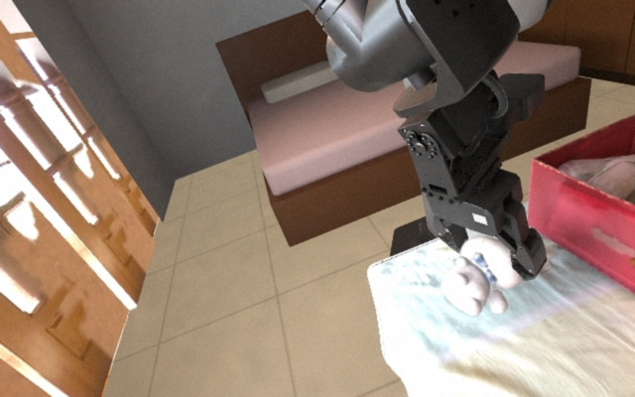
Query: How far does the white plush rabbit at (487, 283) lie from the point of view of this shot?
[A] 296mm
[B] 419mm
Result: B
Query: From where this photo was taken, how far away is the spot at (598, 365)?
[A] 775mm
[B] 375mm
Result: B
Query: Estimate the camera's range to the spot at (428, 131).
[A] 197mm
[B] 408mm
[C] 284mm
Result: C
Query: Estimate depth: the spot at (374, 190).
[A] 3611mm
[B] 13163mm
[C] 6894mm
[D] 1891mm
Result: D
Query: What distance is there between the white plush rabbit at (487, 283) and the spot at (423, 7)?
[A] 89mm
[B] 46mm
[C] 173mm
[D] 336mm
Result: D
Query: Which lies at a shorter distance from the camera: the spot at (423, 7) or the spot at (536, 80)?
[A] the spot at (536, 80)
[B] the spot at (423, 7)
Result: B
